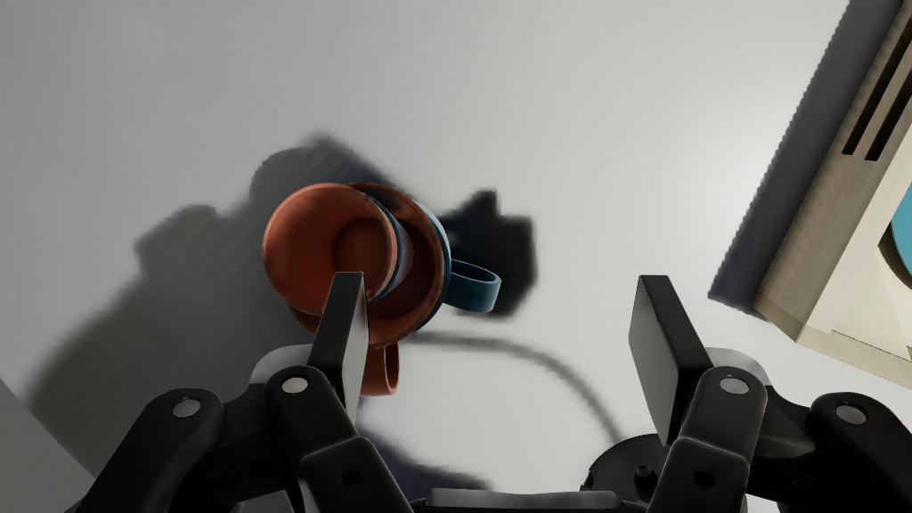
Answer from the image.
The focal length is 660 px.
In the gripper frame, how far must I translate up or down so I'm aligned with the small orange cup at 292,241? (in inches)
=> The gripper should go 0.5 inches down.
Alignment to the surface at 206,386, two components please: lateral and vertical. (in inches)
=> Just 5.2 inches left and 4.8 inches down.
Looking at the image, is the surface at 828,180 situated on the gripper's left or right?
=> right
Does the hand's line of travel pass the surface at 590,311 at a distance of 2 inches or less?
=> no
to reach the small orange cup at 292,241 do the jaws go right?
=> no
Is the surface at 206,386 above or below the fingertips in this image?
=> The surface at 206,386 appears below the fingertips in the image.
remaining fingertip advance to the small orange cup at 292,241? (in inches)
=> 1.8 inches ahead.
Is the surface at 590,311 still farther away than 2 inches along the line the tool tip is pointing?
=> yes
